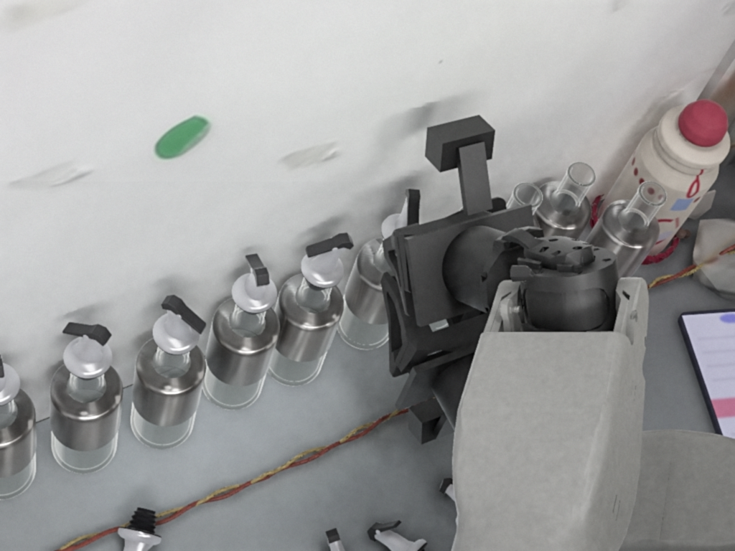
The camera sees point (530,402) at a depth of 29.0 in.
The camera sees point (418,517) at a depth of 42.2 in.
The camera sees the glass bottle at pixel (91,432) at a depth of 37.9 in.
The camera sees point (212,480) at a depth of 41.5 in.
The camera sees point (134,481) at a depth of 40.9 in.
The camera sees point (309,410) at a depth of 43.4 in.
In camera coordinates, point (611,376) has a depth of 28.8 in.
